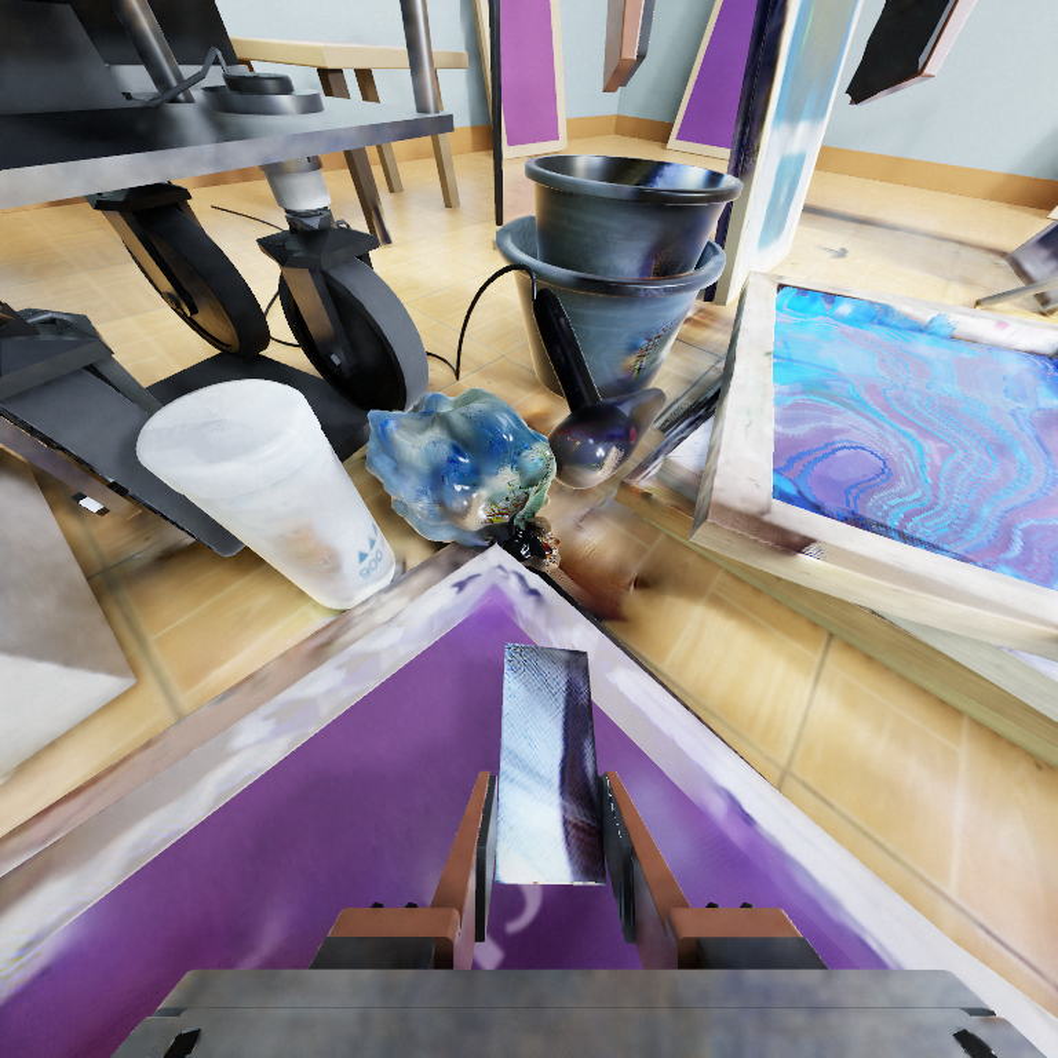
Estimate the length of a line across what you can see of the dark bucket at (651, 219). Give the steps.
Physical span: about 20.8 cm
Edge pixels: (534, 210), (716, 224)
Span in the image = sqrt((716 - 534)^2 + (224 - 210)^2) = 183 px
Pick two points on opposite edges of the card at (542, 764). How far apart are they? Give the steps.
Physical span: about 4.1 cm
Edge pixels: (500, 762), (596, 767)
Span in the image = sqrt((596 - 500)^2 + (767 - 762)^2) = 96 px
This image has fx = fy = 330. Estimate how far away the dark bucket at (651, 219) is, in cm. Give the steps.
Depth = focal length * physical span / span in the image = 330 * 20.8 / 183 = 37.5 cm
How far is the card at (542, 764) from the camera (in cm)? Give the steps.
Depth = focal length * physical span / span in the image = 330 * 4.1 / 96 = 14.1 cm
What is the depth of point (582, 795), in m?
0.135
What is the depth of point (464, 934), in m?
0.082
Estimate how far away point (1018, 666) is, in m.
0.240
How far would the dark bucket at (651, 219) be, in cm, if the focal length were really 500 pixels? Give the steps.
Depth = focal length * physical span / span in the image = 500 * 20.8 / 183 = 56.8 cm
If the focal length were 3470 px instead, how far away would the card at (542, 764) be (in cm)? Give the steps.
Depth = focal length * physical span / span in the image = 3470 * 4.1 / 96 = 148.2 cm
